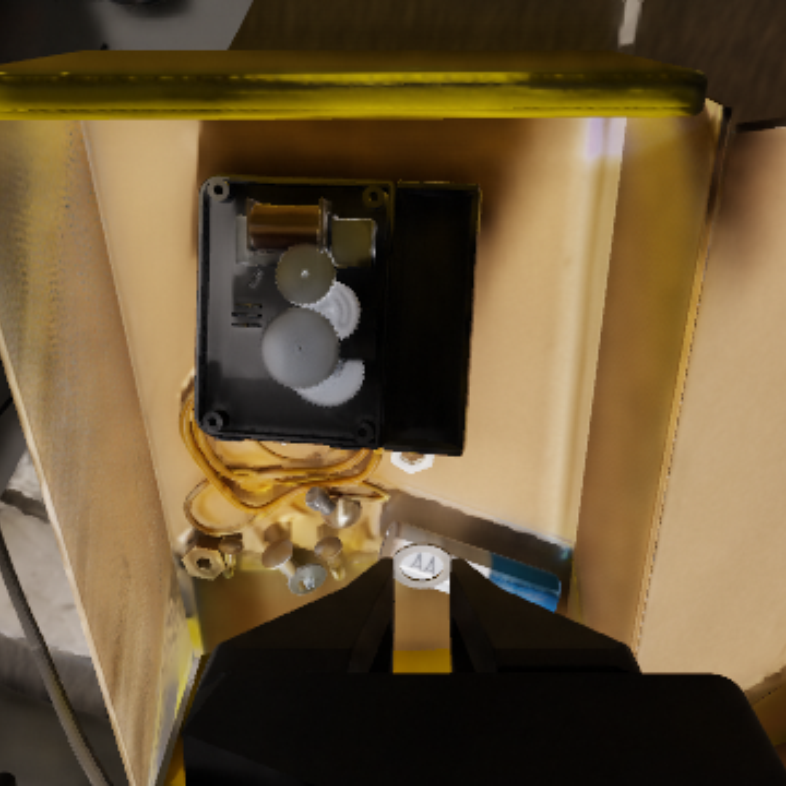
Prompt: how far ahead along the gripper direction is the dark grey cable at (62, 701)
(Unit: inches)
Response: It's 0.4 in.

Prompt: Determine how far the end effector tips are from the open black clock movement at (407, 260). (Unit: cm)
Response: 7.3 cm, roughly.

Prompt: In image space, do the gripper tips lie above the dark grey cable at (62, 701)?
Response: Yes.

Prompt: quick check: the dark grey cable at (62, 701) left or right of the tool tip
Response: Pretty sure it's left.

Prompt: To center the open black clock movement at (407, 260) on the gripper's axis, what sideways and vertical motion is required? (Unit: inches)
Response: Move 0.1 in left and 2.8 in up.

